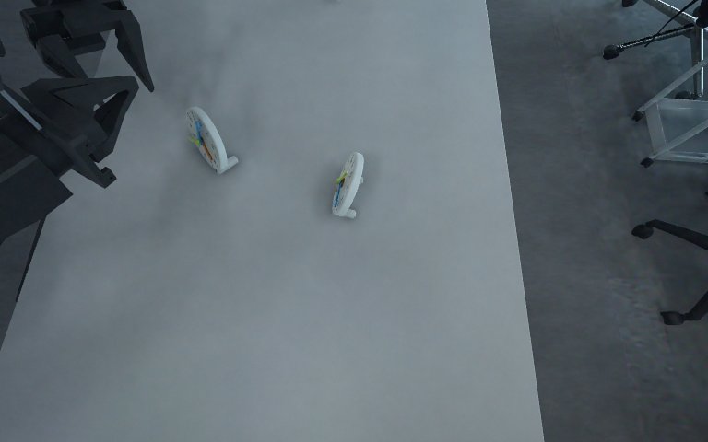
From the camera's viewpoint, is the spot at pixel [601, 49] closer in than the white teaching clock at [198, 119]?
No
From the camera's viewpoint, is the spot at pixel [99, 73] closer in than the spot at pixel [146, 250]?
No
From the camera's viewpoint, is the spot at pixel [385, 315] closer in than the spot at pixel [642, 179]?
Yes
From the camera's viewpoint, is the spot at pixel [555, 108] closer in than the spot at pixel [525, 424]?
No
How long would a straight line from the spot at pixel [555, 108] to the white teaching clock at [198, 119] be?
I get 155.0 cm.
